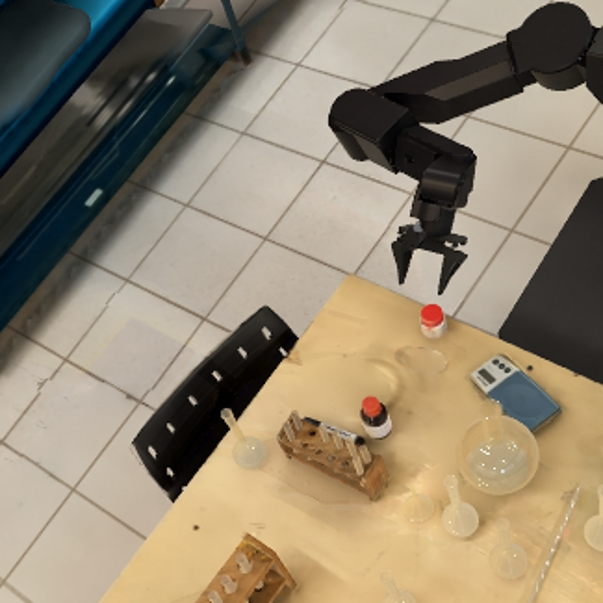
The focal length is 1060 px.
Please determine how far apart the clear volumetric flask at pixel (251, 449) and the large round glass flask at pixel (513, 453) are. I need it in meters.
0.44m

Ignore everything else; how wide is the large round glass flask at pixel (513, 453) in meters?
0.12m

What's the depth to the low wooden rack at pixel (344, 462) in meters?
1.79m

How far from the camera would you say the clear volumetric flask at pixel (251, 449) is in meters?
1.88m

